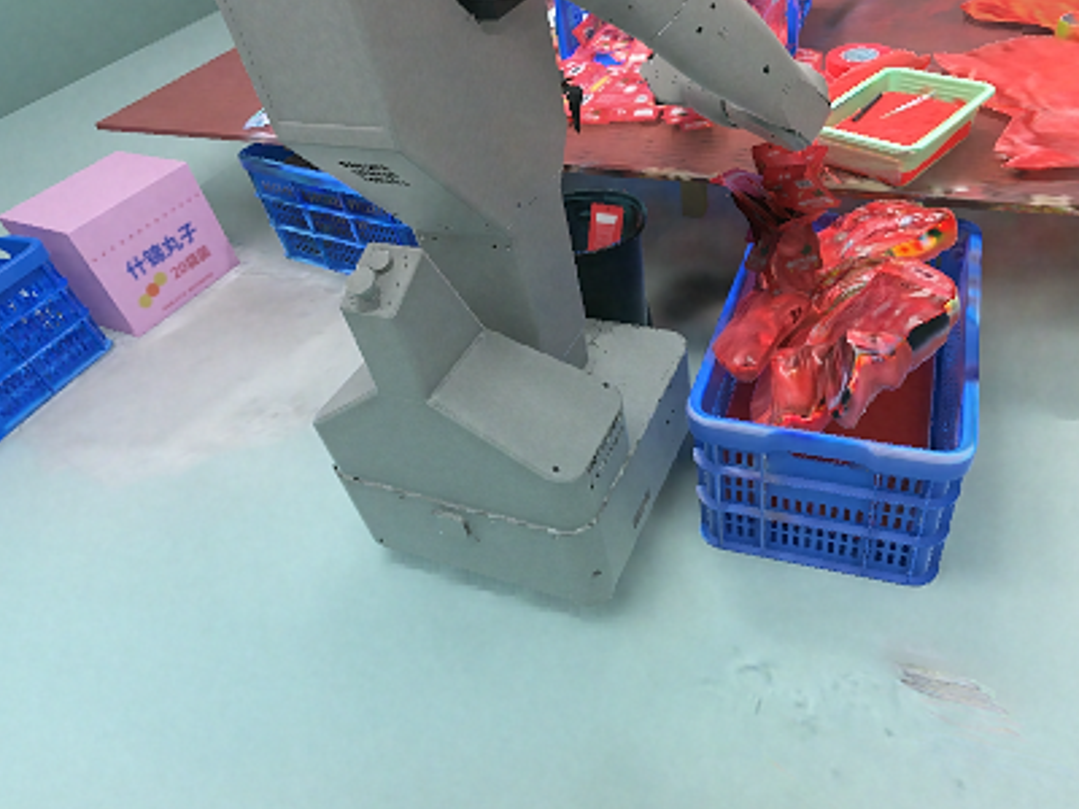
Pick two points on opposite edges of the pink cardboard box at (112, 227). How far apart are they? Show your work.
Actual span ≈ 45.9 cm
Endpoints: (81, 171), (164, 320)
Span in the image = √((164 - 81)² + (320 - 171)²) = 171 px
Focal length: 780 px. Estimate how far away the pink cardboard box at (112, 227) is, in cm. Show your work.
Distance from the camera = focal length · actual span / span in the image = 780 · 45.9 / 171 = 209.4 cm
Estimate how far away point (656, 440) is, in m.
1.379
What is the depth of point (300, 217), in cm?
219.9
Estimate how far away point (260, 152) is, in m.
2.204
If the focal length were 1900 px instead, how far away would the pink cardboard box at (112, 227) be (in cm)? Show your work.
Distance from the camera = focal length · actual span / span in the image = 1900 · 45.9 / 171 = 510.0 cm
